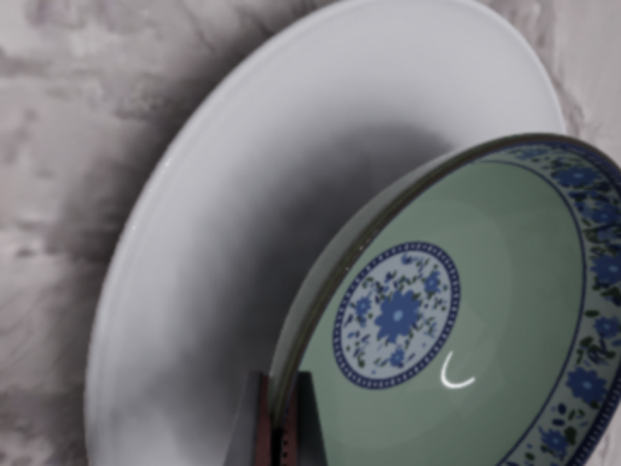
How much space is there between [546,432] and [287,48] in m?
0.177

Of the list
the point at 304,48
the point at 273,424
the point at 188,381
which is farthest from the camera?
the point at 188,381

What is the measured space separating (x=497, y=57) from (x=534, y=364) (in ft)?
0.393

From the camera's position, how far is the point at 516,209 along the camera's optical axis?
224 millimetres

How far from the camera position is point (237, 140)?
0.598ft

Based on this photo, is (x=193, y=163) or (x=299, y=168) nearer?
(x=193, y=163)

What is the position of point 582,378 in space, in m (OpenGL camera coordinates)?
(0.103, -0.055, -0.247)

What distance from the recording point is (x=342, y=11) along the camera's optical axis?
0.177 meters

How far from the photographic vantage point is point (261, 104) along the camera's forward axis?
0.596 feet

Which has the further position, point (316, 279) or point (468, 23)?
point (468, 23)

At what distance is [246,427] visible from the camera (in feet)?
0.507

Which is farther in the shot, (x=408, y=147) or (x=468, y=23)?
(x=408, y=147)

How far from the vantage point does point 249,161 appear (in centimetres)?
19.2

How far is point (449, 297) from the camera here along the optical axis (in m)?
0.246

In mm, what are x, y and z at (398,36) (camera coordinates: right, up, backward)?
(29, 65, -206)

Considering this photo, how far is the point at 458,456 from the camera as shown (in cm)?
24.8

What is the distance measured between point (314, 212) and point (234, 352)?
0.055 meters

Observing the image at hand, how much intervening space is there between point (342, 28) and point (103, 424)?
0.130 meters

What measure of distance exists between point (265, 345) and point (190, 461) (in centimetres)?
4.5

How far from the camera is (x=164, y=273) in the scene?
0.180m

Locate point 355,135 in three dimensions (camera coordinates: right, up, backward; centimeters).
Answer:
(1.6, 3.5, -22.3)

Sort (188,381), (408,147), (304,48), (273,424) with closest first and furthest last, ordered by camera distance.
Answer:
(273,424), (304,48), (188,381), (408,147)

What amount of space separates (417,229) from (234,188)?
0.068 metres
